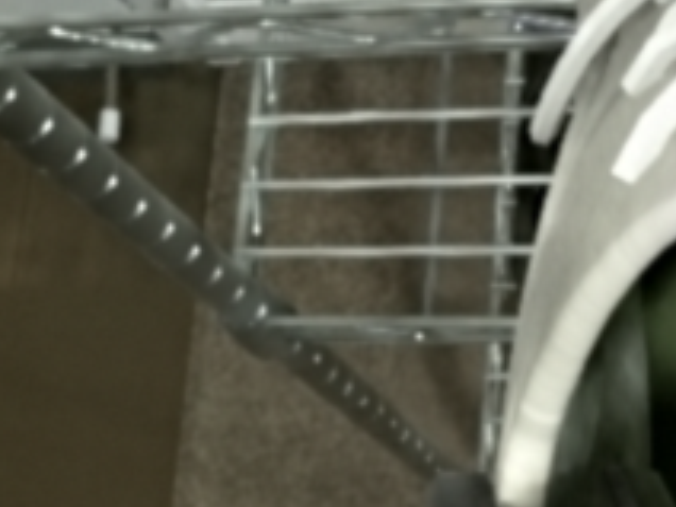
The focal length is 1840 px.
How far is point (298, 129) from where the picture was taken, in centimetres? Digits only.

145.5

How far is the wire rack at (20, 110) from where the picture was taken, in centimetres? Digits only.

56.2

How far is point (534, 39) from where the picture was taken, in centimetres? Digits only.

47.3

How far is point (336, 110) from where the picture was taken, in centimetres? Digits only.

145.1

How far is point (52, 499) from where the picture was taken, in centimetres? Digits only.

141.7

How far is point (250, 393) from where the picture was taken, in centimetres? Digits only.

139.6

